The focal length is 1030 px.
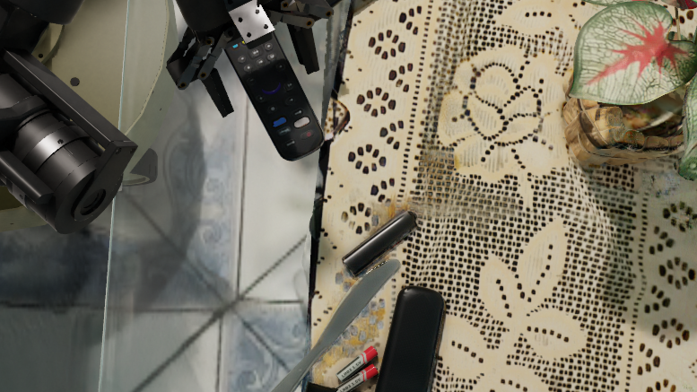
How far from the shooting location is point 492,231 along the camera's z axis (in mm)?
987

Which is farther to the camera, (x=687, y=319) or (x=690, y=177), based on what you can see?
(x=687, y=319)

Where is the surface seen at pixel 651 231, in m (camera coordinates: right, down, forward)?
(0.294, 0.035, 0.998)

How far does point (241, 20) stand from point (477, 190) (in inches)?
11.33

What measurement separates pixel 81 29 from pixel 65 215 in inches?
29.93

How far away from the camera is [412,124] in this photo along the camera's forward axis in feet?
3.27

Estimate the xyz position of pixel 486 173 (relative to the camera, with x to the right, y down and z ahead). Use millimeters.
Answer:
(134, -22, 996)

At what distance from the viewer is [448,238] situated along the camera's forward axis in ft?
3.22

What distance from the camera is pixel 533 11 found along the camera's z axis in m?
1.02

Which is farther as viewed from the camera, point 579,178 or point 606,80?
point 579,178

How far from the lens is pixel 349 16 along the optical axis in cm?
101.0

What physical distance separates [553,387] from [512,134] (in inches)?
9.69

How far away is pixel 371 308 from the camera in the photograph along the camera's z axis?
38.08 inches

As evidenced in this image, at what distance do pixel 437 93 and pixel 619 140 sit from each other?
188 mm

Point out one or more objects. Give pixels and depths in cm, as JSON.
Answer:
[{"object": "black tv remote", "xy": [259, 82], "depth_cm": 97.7}, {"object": "potted plant", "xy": [644, 87], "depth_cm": 80.4}, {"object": "slim black cover", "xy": [382, 235], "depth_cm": 97.1}]

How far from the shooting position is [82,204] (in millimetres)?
725

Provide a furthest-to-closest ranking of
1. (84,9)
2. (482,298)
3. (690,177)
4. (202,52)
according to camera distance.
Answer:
1. (84,9)
2. (482,298)
3. (202,52)
4. (690,177)

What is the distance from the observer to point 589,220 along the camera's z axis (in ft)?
3.27
